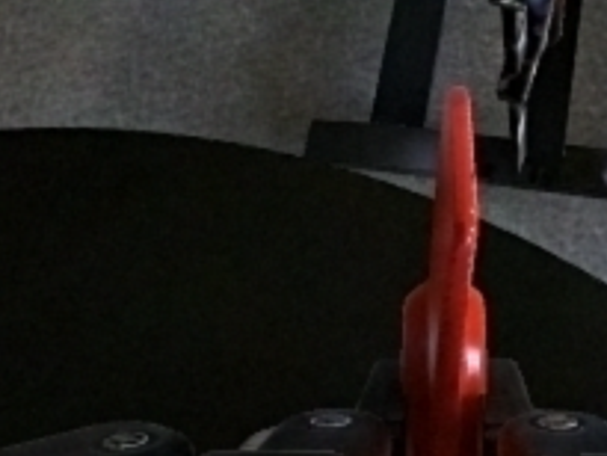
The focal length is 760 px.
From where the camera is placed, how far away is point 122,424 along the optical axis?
0.082m

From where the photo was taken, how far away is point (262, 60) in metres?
1.261

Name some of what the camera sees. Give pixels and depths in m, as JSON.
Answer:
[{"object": "small red silicone scraper", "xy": [439, 362], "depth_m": 0.080}]

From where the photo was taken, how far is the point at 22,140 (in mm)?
408

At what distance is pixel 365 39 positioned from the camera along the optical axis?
1.218 meters

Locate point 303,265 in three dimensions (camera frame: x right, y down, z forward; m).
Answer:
(0.003, 0.015, 0.350)

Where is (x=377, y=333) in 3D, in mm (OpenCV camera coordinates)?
(34, 44, 333)

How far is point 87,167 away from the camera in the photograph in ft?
1.291

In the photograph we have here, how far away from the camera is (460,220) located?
2.67 inches

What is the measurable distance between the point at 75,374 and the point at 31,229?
74 mm

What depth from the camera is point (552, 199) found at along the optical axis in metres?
1.068

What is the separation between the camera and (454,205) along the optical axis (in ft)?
0.227
